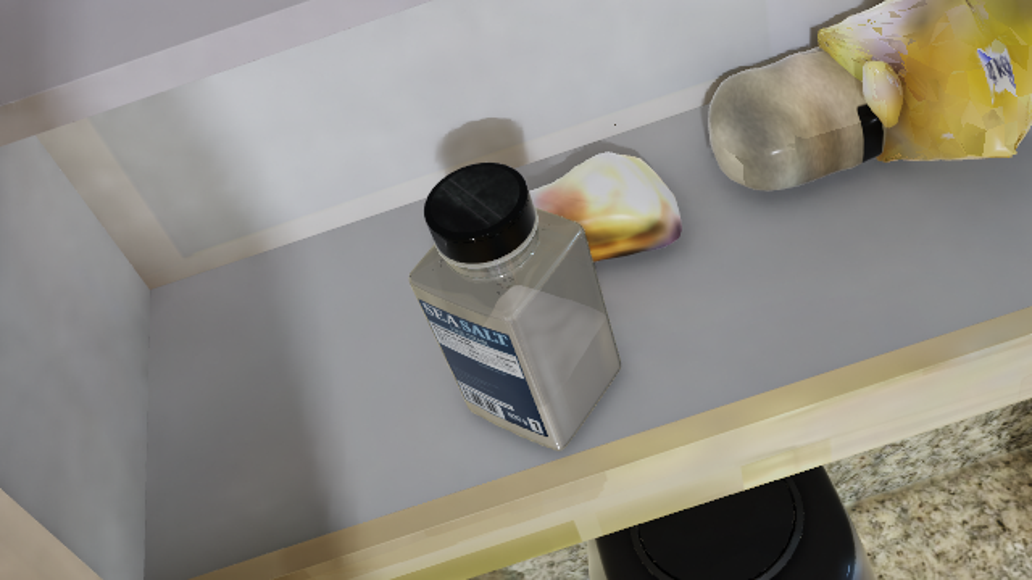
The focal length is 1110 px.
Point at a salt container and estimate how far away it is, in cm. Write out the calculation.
Pixel: (513, 368)
Endpoints: (448, 365), (606, 306)
Apparent span = √((606 − 448)² + (365 − 306)²) = 169 px
Real span ≈ 9.6 cm
Distance = focal length × real span ÷ apparent span = 1110 × 9.6 ÷ 169 = 63.1 cm
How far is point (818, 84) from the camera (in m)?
0.73
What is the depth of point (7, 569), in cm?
46.3
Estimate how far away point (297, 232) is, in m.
0.82
